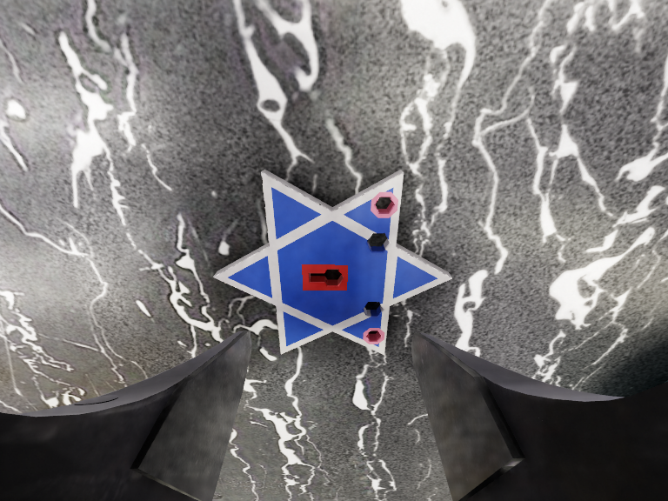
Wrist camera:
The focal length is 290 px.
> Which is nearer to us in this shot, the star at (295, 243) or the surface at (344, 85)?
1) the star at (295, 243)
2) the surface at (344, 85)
2
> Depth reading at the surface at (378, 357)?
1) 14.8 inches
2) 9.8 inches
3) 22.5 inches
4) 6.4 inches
4
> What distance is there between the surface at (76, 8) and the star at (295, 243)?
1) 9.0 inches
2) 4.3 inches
2
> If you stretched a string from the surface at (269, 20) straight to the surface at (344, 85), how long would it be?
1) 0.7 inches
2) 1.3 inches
2
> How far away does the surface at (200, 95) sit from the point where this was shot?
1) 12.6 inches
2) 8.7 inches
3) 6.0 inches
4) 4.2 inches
4
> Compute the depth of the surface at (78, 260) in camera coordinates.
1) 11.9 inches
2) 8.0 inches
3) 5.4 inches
3
